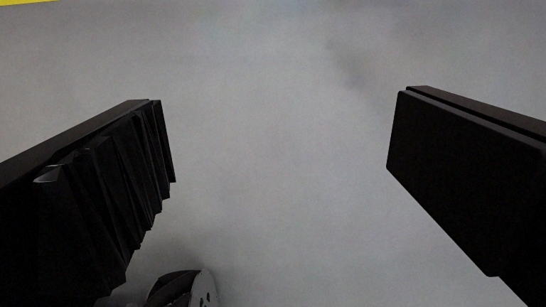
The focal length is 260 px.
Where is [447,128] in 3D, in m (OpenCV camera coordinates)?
(0.039, -0.006, 0.059)

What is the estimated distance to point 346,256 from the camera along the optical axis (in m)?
0.56

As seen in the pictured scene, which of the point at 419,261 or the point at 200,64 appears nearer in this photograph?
the point at 200,64

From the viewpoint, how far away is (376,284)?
57.6cm

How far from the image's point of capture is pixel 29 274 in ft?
0.12

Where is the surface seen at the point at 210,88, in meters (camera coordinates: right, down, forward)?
(-0.111, -0.116, 0.470)

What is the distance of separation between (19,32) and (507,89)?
86.2 centimetres

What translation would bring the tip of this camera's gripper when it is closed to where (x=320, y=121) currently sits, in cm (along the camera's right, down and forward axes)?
(8.7, -5.4, 40.5)

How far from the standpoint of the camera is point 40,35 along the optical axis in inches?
17.35

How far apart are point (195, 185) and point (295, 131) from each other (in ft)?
0.72

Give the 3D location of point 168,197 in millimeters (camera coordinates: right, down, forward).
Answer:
(-32, 14, 82)

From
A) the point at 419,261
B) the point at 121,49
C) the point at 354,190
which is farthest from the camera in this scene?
the point at 419,261

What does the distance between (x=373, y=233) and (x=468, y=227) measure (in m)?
0.54

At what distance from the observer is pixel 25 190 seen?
0.120 feet

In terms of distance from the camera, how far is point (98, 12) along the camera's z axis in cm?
43.6

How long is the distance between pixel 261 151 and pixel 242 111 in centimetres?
8.2

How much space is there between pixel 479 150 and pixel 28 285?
0.08 m

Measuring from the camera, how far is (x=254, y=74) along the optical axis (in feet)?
1.53

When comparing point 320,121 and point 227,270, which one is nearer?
point 320,121

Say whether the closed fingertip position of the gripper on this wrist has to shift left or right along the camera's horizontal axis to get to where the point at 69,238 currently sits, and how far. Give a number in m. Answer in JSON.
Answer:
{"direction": "left", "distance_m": 0.035}

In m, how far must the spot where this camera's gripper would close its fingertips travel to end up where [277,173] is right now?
0.43

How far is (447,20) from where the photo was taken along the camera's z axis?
457 mm

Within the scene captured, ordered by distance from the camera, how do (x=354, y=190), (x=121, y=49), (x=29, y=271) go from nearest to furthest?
(x=29, y=271)
(x=121, y=49)
(x=354, y=190)

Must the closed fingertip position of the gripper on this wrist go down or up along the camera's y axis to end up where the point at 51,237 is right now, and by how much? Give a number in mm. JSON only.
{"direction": "down", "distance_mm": 18}

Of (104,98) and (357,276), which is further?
(357,276)

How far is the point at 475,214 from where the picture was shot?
2.07 inches

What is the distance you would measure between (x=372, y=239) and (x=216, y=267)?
33.2 cm
